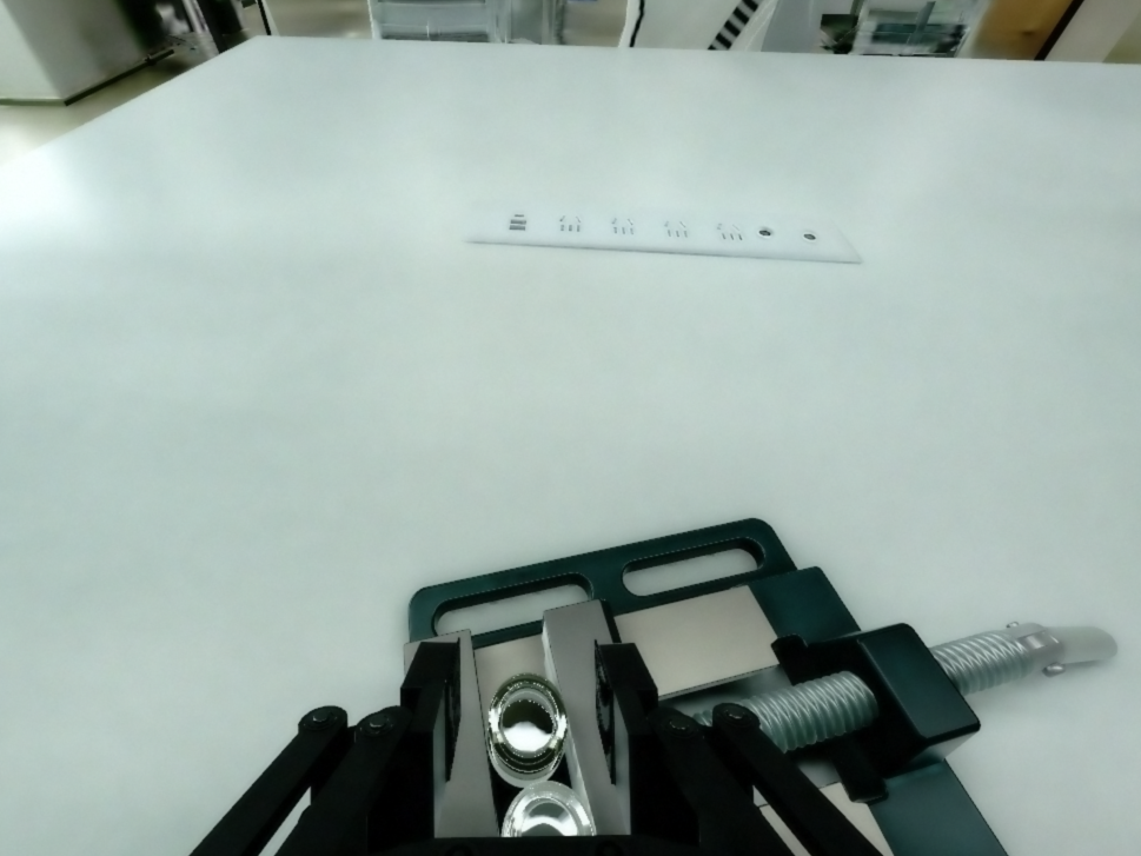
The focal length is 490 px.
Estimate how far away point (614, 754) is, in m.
0.089
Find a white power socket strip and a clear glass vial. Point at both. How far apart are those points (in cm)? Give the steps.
White power socket strip: at (530, 217), depth: about 40.4 cm
Clear glass vial: at (535, 752), depth: about 11.5 cm
Gap in the image plane: about 21.2 cm
Depth gap = 40.4 - 11.5 = 28.9 cm
Distance = sqrt(gap in the image plane^2 + depth gap^2) = sqrt(21.2^2 + 28.9^2) = 35.8 cm
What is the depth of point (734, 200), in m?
0.433
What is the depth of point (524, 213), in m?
0.408
